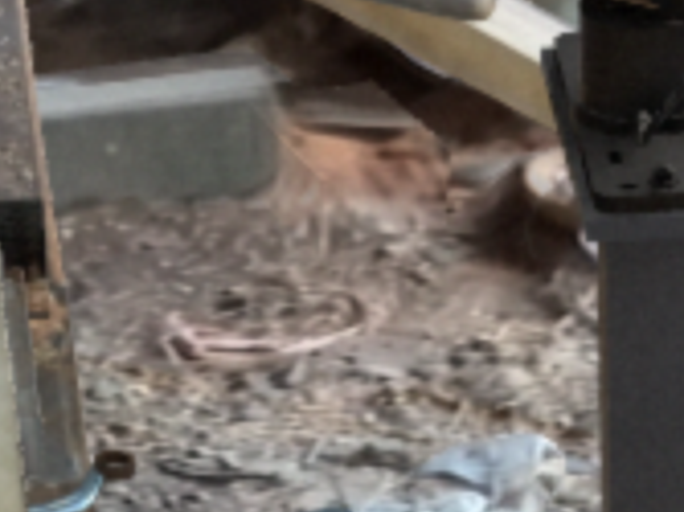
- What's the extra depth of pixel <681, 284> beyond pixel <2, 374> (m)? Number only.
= 0.68
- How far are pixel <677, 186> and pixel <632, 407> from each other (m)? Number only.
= 0.17
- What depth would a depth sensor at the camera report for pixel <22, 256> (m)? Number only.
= 3.83
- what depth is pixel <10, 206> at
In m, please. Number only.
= 3.81
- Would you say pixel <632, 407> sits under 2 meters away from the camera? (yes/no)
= no
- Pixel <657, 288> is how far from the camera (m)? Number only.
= 3.99
